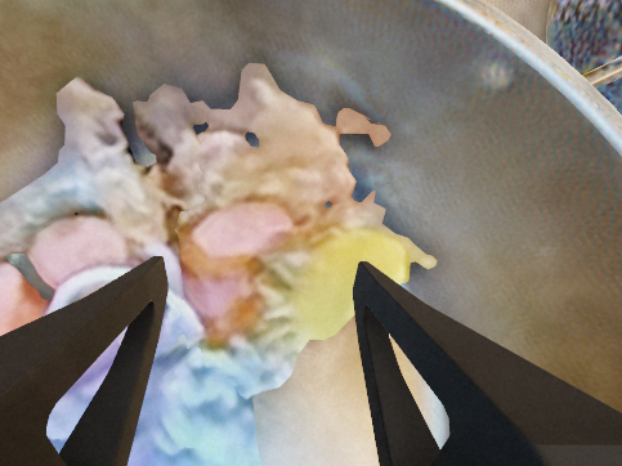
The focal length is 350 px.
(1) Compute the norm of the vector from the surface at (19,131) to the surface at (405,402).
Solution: 16.8 cm.
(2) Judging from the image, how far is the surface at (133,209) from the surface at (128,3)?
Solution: 7.6 cm.
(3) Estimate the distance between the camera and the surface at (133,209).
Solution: 14.7 cm.
